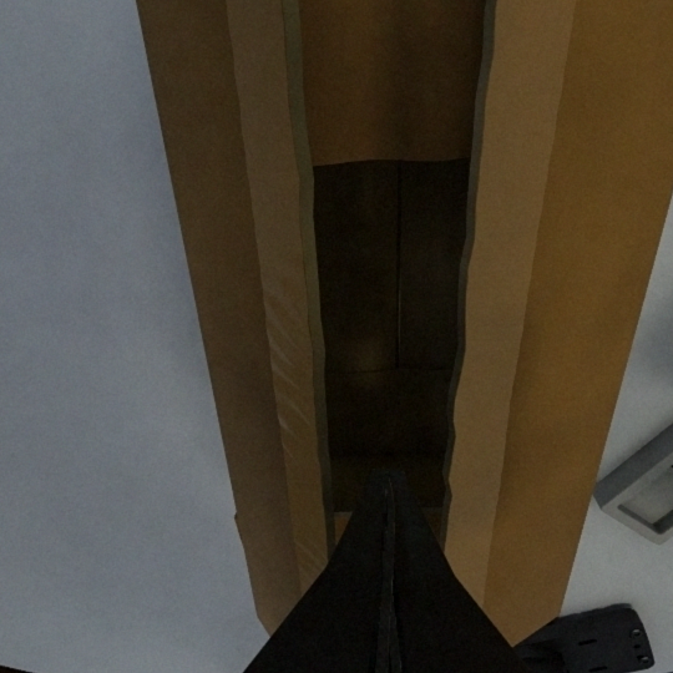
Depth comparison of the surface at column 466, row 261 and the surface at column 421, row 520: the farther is the surface at column 466, row 261.
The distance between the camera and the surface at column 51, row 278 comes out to 26.3 cm.
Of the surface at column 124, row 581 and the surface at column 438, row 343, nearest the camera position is the surface at column 438, row 343.
